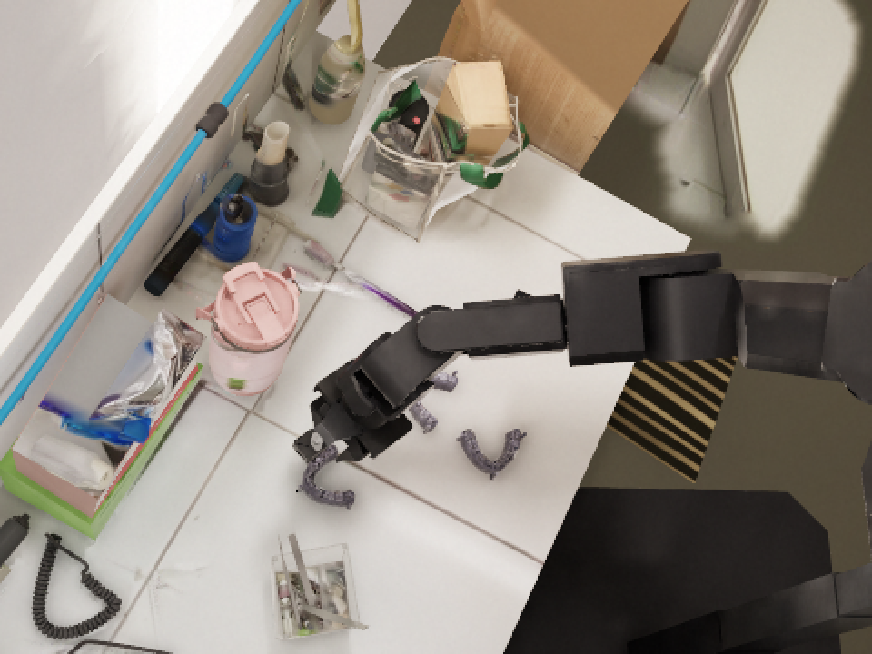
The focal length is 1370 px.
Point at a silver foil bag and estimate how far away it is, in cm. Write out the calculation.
Position in the image: (133, 384)
Opposite edges: (119, 421), (185, 323)
Apparent size = √((185 − 119)² + (421 − 323)²) = 118 px
Real size ≈ 12.4 cm
Distance = focal length × real size ÷ apparent size = 1370 × 12.4 ÷ 118 = 144.0 cm
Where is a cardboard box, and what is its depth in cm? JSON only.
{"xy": [480, 109], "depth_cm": 158.6}
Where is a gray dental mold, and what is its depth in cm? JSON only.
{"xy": [311, 473], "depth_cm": 163.3}
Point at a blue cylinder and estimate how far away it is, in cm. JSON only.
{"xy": [238, 238], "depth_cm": 164.9}
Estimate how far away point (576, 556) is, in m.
2.026
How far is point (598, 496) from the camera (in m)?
2.065
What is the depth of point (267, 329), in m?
1.478
